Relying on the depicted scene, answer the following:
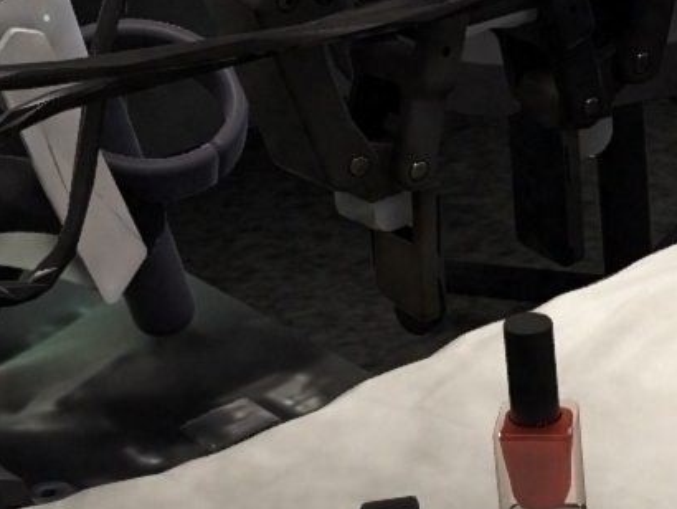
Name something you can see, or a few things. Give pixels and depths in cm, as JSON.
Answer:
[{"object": "red nail polish", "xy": [532, 460], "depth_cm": 80.1}]

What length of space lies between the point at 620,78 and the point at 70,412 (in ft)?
1.807

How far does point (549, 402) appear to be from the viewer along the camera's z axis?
80.0 centimetres

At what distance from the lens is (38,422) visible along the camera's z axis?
3.648 ft

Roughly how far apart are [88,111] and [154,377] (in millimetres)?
625

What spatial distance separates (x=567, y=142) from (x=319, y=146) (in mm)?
81

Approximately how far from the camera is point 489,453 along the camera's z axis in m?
0.877

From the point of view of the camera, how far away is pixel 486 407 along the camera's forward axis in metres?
0.910

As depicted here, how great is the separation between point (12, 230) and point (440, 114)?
0.473 meters

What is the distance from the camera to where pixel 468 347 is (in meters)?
0.962

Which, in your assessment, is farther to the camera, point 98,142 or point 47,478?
point 47,478

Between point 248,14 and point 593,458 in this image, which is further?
point 593,458

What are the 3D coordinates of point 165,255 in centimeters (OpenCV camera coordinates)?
(-8.2, 0.0, 113.3)

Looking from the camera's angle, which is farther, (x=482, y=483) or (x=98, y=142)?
(x=482, y=483)

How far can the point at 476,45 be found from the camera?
7.505ft

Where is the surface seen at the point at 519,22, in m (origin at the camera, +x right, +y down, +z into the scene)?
(0.045, -0.058, 0.593)

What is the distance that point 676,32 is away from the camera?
7.415 feet

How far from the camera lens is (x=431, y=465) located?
2.874 feet
